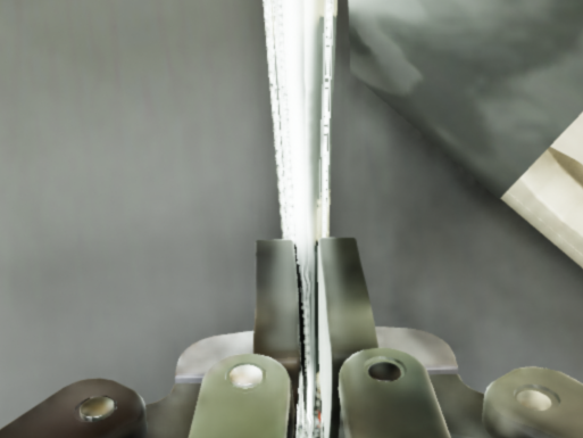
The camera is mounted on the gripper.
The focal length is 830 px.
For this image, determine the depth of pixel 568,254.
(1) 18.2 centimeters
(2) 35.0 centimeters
1
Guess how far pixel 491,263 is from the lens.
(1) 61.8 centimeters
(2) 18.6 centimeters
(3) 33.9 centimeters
2
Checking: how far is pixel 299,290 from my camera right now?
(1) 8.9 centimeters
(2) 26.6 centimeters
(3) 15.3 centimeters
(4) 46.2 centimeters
3
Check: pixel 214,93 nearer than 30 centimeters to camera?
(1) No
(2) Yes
2
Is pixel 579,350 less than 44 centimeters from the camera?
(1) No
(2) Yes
2
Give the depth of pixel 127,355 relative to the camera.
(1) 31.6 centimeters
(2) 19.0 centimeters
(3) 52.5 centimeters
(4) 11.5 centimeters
2
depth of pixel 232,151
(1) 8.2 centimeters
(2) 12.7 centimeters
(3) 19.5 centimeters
3
